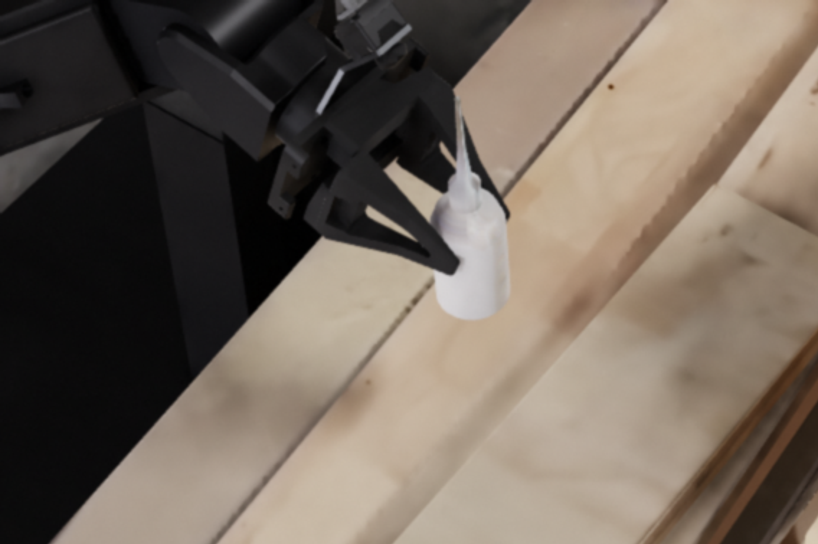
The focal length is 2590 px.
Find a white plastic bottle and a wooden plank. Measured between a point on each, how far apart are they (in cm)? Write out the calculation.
White plastic bottle: pixel (478, 241), depth ≈ 133.7 cm
Wooden plank: pixel (679, 330), depth ≈ 137.7 cm
Offset across the image ≈ 11.6 cm
Depth offset = 137.7 − 133.7 = 4.0 cm
Straight-line distance = √(offset across the image² + depth offset²) = √(11.6² + 4.0²) = 12.3 cm
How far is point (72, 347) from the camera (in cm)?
226.0
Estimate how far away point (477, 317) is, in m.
1.381
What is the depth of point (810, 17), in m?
1.641
